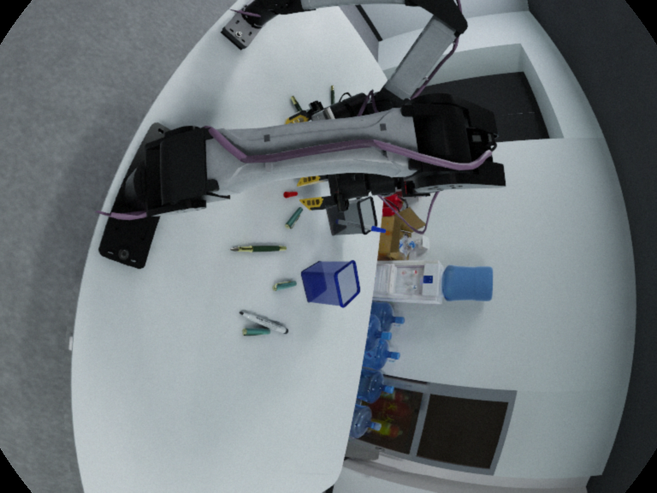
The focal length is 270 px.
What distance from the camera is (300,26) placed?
587 millimetres

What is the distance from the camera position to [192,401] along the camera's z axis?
0.346 metres

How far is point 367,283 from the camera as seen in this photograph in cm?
85.3

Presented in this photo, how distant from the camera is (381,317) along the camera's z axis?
231.6cm

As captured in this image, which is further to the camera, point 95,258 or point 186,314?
point 186,314

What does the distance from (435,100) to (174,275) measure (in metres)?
0.400

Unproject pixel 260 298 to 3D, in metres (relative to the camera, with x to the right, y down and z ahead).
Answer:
(-0.130, 0.099, 0.489)

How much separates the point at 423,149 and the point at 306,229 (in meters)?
0.407

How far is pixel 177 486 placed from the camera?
0.278 meters

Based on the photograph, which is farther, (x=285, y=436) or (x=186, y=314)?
(x=285, y=436)

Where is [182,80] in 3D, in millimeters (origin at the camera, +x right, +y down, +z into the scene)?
(-245, -278, 339)

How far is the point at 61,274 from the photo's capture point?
0.740 metres

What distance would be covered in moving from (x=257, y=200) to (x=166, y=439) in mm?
463

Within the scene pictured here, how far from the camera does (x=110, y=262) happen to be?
0.268 metres

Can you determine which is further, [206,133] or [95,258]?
[95,258]

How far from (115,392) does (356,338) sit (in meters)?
0.669

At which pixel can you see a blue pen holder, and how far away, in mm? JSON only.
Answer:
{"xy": [342, 291], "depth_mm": 630}

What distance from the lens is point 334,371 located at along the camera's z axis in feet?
2.250
